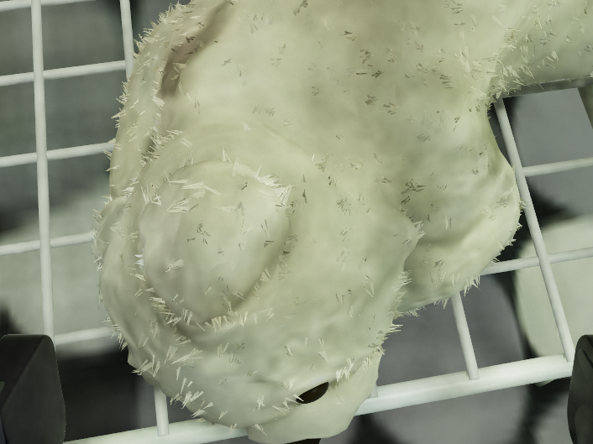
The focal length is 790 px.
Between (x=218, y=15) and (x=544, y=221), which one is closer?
(x=218, y=15)

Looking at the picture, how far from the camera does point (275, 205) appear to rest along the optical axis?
4.89 inches

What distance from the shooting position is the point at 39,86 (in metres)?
0.23

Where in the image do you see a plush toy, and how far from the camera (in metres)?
[232, 182], 0.126 metres

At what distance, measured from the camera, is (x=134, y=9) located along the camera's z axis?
1.224 feet

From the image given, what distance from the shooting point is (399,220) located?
0.502 feet

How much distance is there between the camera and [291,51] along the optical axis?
15.4 cm

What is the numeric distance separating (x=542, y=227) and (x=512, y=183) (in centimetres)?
23.5

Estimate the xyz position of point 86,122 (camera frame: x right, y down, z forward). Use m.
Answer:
(-0.097, -0.047, 0.369)

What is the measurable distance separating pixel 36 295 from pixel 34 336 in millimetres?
257

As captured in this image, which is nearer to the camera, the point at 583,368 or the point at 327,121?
the point at 583,368

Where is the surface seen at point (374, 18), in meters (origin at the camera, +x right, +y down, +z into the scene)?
(0.015, -0.040, 0.154)

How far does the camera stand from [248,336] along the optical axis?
5.45 inches

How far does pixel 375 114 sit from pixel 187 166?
4.1 centimetres

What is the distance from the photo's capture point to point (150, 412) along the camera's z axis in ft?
1.11

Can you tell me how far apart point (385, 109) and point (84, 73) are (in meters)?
0.12

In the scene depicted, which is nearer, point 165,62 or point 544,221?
point 165,62

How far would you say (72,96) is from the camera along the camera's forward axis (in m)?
0.37
